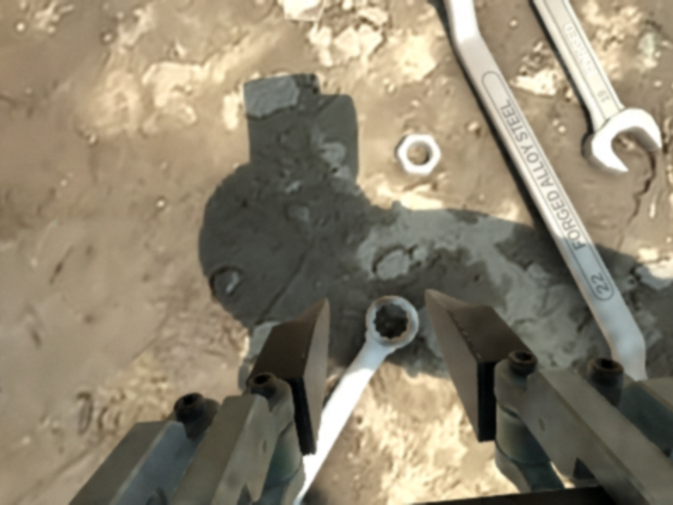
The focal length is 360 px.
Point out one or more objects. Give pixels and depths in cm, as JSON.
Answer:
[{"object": "silver open end wrench", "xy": [582, 61], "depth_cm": 18.3}, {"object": "silver nut", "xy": [429, 139], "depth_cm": 18.6}, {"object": "silver ring wrench", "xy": [335, 420], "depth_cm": 18.3}]

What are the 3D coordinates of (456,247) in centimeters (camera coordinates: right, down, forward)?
(6.6, -0.3, 19.1)

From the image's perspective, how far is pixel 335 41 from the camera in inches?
8.01

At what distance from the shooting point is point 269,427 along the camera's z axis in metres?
0.062

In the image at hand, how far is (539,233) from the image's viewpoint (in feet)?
0.615

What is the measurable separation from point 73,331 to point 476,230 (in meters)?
0.230

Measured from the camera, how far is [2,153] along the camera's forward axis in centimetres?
21.7

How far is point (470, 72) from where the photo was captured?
7.41 inches

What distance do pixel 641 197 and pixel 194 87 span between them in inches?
10.05

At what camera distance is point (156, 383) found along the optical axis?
201mm

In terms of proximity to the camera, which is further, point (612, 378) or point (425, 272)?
point (425, 272)

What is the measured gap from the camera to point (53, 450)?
0.668 feet

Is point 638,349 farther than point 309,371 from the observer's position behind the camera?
Yes

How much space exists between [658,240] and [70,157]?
32.9cm

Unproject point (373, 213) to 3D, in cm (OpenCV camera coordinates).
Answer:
(2.1, -2.1, 19.6)

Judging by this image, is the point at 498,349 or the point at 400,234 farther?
the point at 400,234

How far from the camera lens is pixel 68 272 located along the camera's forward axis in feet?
0.686

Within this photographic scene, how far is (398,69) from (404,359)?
0.528ft
